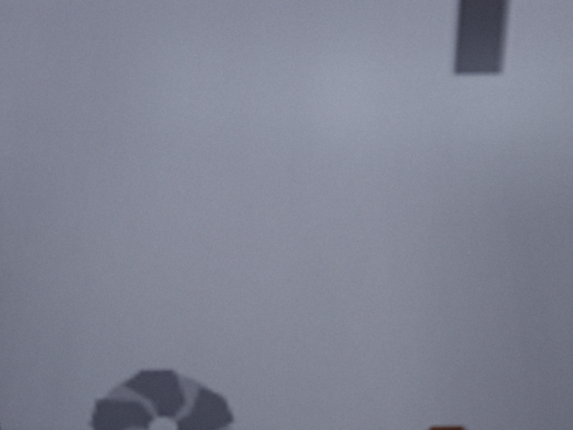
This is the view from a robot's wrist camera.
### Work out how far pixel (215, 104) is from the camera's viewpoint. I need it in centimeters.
5.4 cm.

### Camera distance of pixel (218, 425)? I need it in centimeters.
6.4 cm.

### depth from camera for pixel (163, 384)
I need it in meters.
0.062 m.

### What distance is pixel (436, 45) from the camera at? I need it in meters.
0.053 m.

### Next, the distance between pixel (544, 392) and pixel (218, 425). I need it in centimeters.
3.7 cm.

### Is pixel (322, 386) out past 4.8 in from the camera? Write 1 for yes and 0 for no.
0

